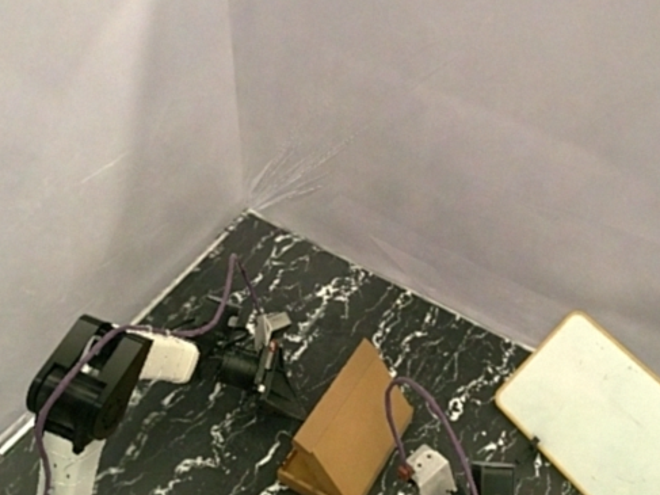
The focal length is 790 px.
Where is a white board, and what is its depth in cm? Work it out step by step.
Position in the image: (559, 403)
Endpoints: (559, 469), (651, 372)
Span in pixels = sqrt((651 - 559)**2 + (469 - 372)**2) = 134 px
Physical span ~ 21.3 cm
Distance from the camera = focal length * physical span / span in pixels = 790 * 21.3 / 134 = 125.6 cm
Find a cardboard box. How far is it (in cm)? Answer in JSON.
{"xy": [328, 457], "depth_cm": 115.1}
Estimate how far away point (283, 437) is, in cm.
129.2
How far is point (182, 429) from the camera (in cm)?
128.8
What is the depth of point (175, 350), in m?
1.07
